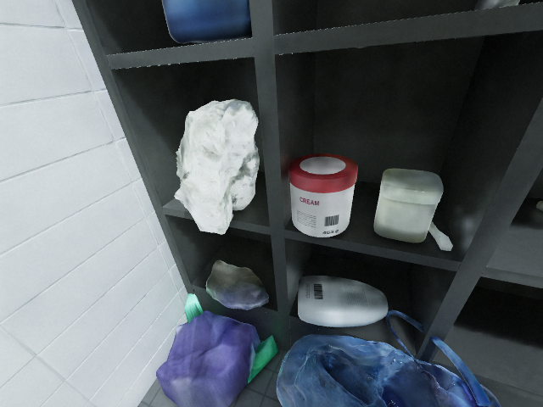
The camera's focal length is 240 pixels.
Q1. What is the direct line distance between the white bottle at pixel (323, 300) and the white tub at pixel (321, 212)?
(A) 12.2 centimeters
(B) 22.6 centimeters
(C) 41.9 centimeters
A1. (B)

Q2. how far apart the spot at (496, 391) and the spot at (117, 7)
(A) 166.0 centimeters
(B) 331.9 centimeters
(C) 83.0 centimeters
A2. (C)

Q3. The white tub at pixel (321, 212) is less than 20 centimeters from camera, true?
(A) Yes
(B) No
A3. (B)

